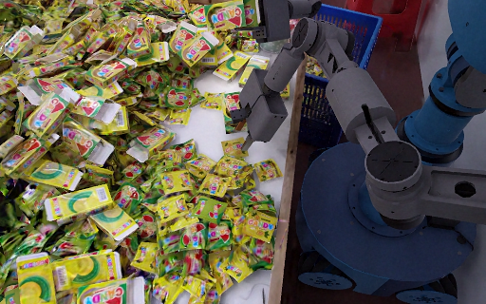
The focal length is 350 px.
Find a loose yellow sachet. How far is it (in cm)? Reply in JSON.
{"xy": [264, 170], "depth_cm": 82.6}
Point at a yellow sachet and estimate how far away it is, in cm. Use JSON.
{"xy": [234, 146], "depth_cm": 86.5}
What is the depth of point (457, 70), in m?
0.668
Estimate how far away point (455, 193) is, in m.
0.431
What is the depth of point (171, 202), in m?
0.743
